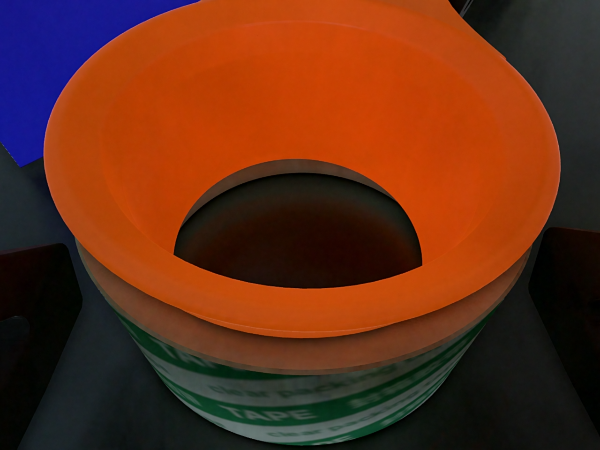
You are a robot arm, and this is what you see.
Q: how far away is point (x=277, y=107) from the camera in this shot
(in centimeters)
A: 10.6cm.
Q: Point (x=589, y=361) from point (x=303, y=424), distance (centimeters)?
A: 4.7cm.
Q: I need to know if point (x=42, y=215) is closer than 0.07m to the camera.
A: No.
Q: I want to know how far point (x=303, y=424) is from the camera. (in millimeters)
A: 67mm.
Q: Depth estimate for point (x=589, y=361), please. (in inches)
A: 2.4in.
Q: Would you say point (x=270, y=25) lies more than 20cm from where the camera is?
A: No.
